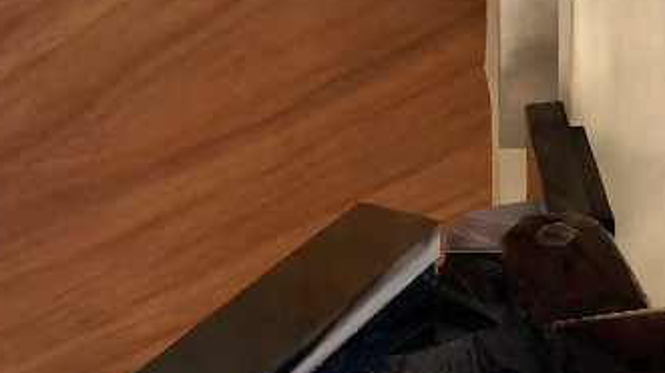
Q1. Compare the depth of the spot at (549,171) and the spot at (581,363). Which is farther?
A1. spot at (549,171)

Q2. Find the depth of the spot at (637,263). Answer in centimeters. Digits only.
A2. 16.3

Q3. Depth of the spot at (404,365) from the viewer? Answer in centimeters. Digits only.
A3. 11.8

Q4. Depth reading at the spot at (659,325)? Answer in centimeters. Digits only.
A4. 10.0

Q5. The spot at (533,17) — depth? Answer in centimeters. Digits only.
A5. 18.5

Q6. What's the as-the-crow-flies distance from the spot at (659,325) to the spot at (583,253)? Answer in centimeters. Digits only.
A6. 2.1

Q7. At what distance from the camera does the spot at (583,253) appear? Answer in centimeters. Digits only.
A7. 12.0

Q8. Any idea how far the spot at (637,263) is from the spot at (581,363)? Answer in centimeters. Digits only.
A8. 7.0

